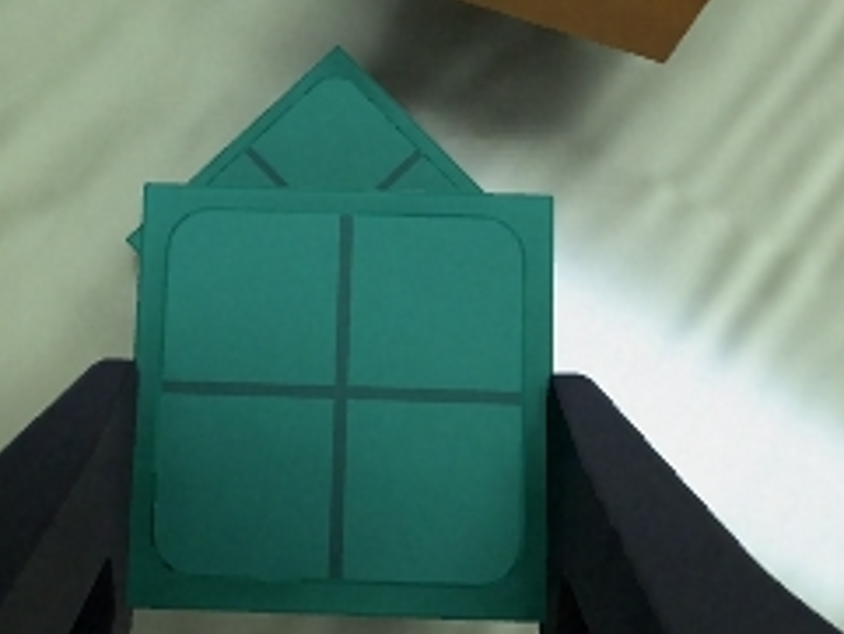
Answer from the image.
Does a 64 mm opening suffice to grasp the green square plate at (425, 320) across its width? Yes.
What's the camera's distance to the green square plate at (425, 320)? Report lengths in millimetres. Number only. 112
